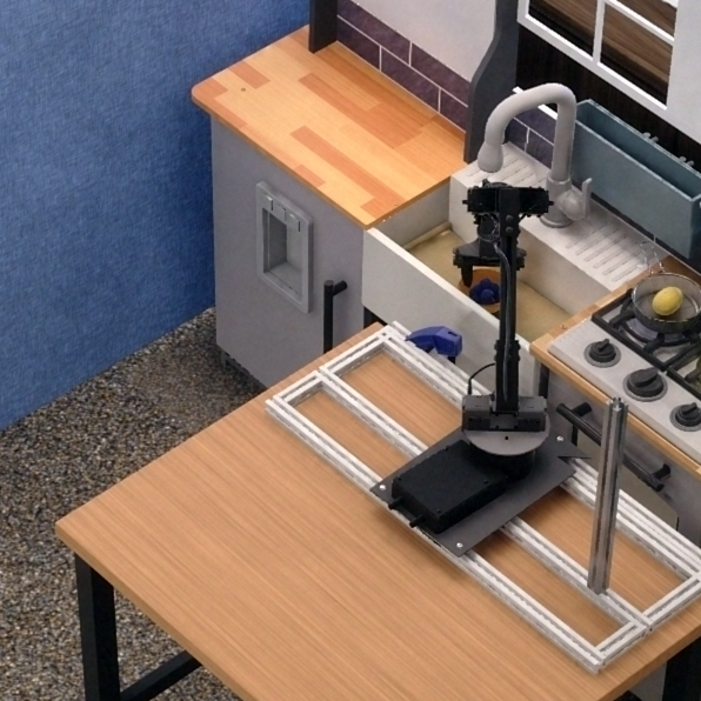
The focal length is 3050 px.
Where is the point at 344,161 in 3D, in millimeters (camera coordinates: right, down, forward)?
(-9, -269, 4345)

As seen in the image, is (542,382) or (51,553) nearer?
(542,382)

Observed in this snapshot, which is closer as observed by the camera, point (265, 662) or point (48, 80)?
point (265, 662)

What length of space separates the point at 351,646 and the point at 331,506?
23.4cm

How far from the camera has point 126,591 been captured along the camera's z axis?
3770 millimetres

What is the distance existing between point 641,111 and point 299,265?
0.563 metres

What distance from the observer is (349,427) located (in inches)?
156.06

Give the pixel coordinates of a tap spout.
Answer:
(556, 95)

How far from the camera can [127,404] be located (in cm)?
473.7

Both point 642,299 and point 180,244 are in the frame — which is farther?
point 180,244

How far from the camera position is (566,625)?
369.8cm

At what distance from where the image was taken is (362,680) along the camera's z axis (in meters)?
3.657

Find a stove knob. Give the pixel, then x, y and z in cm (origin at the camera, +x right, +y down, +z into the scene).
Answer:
[648, 376], at (39.0, 3.5, 398.8)

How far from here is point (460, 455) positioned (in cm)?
383.5

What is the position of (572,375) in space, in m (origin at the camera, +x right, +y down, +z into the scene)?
(0.294, 0.034, 4.037)

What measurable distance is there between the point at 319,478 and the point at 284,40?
900mm

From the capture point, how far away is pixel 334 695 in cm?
364.0

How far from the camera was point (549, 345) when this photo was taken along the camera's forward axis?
4.066 metres

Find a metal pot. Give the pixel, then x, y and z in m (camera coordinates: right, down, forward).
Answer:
(674, 322), at (0.428, -0.036, 4.027)

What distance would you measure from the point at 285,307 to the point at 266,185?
223 mm
